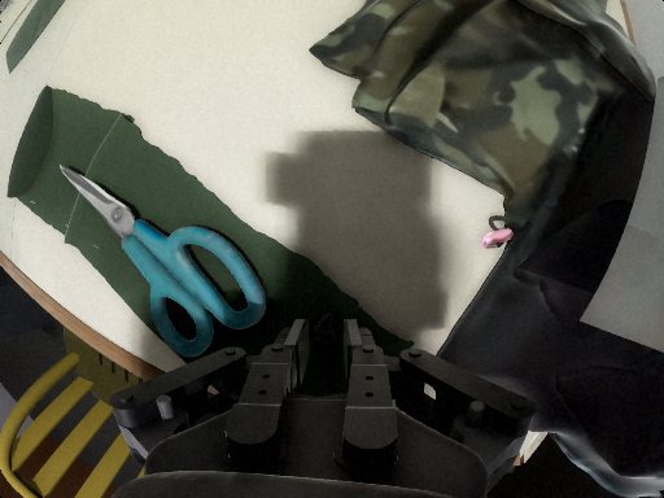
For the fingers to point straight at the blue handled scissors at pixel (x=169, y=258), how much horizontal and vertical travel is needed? 94 millimeters left and 43 millimeters up to line up with the blue handled scissors at pixel (x=169, y=258).
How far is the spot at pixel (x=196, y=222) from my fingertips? Approximately 104 millimeters.
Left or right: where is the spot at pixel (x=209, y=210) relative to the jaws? For the spot at pixel (x=209, y=210), it's left.
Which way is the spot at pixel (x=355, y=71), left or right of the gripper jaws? Right, as far as I can tell.
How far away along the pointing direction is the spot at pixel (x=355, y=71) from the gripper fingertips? 12 millimeters.
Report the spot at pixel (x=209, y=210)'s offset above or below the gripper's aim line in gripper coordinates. The gripper's vertical error to the spot at pixel (x=209, y=210), expressed in its own frame, is 71 millimeters up.
